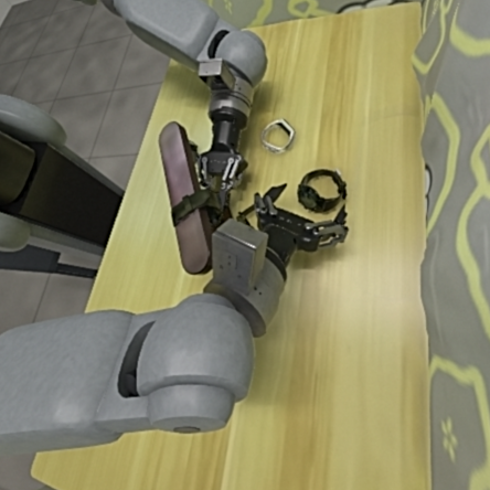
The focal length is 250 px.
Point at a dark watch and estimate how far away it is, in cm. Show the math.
Position in the image: (310, 196)
Edges: (297, 190), (346, 190)
Apparent size = 346 - 297 = 49 px
Physical size ≈ 8.3 cm
Distance = focal length · physical size / apparent size = 250 · 8.3 / 49 = 42.3 cm
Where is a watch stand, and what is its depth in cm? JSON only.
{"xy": [172, 138], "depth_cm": 38.6}
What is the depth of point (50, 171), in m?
0.510
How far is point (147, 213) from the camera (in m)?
0.543
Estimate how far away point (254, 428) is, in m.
0.368
